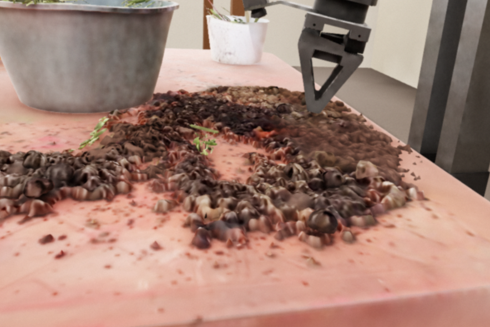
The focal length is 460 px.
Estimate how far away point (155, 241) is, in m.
0.280
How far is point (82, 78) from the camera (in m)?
0.488
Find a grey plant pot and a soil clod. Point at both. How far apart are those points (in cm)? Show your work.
Grey plant pot: at (126, 44), depth ≈ 49.1 cm
Soil clod: at (329, 223), depth ≈ 28.9 cm
Offset across the image ≈ 24.8 cm
Depth offset = 49.1 - 28.9 = 20.2 cm
Straight-line distance = √(offset across the image² + depth offset²) = √(24.8² + 20.2²) = 32.0 cm
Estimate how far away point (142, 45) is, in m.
0.508
